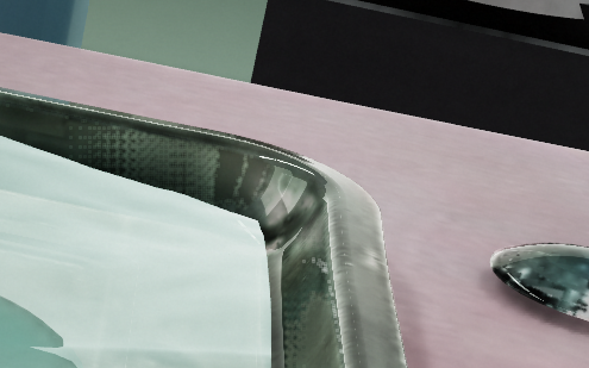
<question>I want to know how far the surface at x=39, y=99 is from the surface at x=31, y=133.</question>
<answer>approximately 0.8 centimeters</answer>
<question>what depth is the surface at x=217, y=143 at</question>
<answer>approximately 45.2 centimeters</answer>
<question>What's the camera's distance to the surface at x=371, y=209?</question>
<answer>approximately 43.0 centimeters</answer>
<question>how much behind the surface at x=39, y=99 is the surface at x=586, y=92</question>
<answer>approximately 25.2 centimeters</answer>
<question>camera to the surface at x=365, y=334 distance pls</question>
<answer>approximately 35.9 centimeters</answer>
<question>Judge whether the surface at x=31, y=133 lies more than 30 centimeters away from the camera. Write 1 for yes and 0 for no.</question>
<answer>1</answer>
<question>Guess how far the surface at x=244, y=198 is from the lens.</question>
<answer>approximately 45.0 centimeters</answer>
